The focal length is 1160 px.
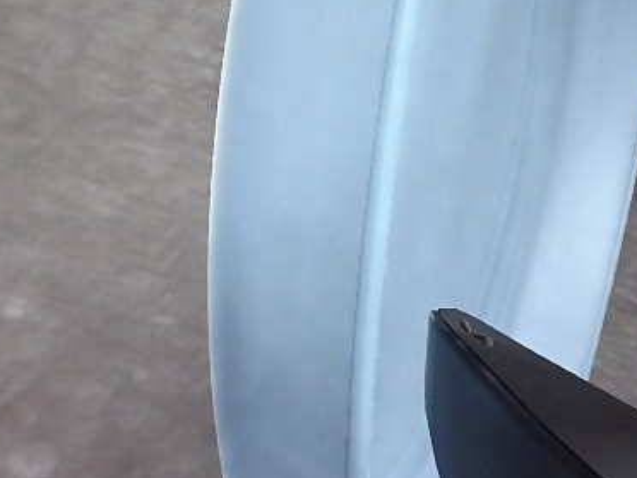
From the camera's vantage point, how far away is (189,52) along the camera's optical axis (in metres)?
0.634

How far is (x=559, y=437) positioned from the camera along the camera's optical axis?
89mm

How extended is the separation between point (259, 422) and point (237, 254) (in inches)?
0.65

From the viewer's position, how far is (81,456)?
41.0 centimetres

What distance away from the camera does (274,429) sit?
0.109 meters

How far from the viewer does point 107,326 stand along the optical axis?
0.463 meters

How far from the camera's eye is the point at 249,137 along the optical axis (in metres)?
0.104

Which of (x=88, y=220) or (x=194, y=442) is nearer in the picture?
(x=194, y=442)

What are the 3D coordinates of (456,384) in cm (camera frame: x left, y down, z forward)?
(-1.3, 1.4, 11.2)

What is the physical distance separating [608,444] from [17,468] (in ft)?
1.146

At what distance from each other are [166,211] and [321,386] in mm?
425

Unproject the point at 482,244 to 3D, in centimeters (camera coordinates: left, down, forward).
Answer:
(-3.4, 0.1, 24.8)

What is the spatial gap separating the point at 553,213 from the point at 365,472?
17.7 centimetres

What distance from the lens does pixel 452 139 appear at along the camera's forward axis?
0.208 meters

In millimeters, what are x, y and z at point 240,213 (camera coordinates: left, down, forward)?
(7, -2, 106)

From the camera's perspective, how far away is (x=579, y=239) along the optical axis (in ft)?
0.888

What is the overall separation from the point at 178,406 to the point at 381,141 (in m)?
0.346

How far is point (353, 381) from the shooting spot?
0.098 m

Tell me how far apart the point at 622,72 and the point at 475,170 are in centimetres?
6.1
